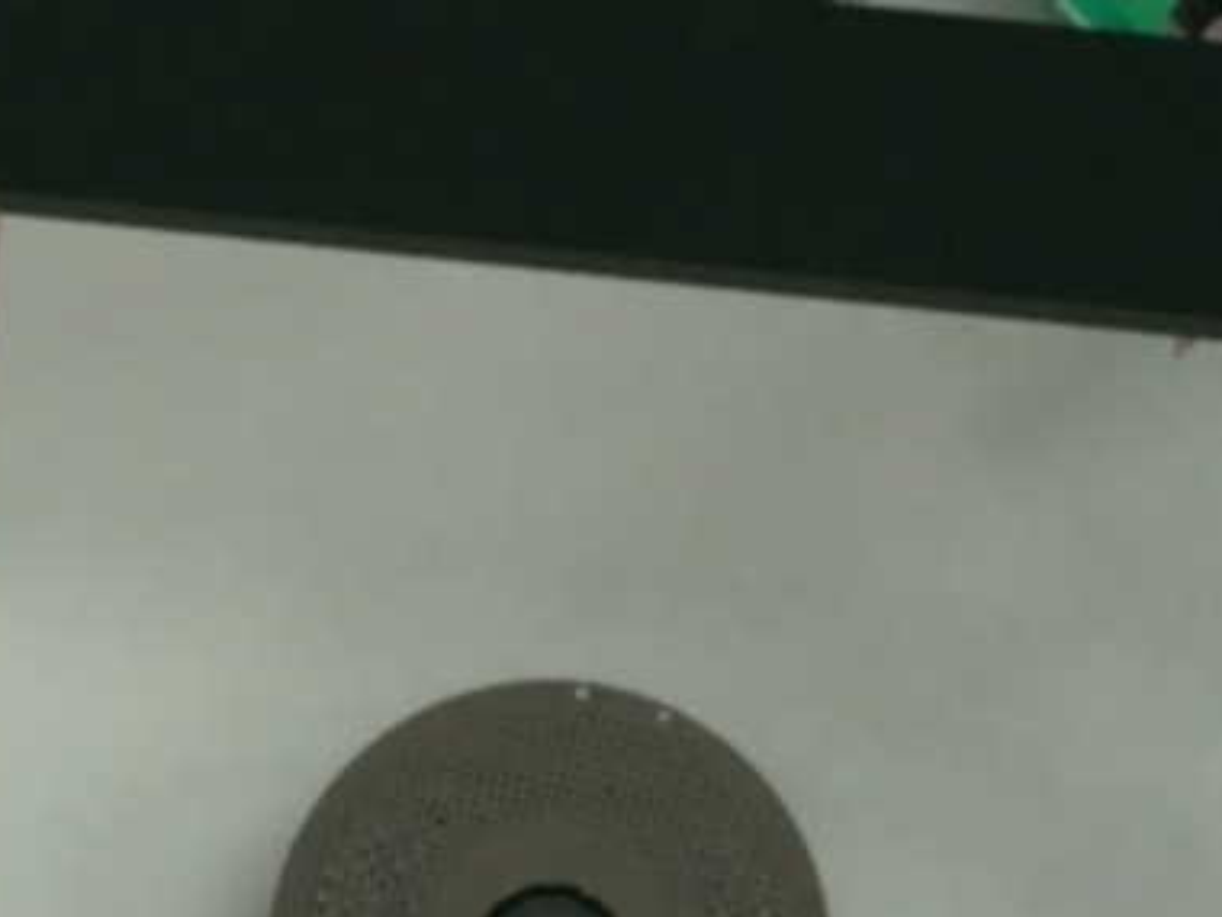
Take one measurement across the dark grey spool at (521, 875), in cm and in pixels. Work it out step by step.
Actual span ≈ 19.2 cm
Edges: (289, 850), (825, 909)
Span in pixels = √((825 - 289)² + (909 - 850)²) = 539 px
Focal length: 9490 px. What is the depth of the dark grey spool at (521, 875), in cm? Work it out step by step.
Depth = focal length · actual span / span in pixels = 9490 · 19.2 / 539 = 338.0 cm
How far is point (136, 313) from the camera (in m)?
3.473
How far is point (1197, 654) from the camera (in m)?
3.440
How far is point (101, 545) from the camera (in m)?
3.467
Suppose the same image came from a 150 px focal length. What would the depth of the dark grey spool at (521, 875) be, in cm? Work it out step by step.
Depth = focal length · actual span / span in pixels = 150 · 19.2 / 539 = 5.3 cm
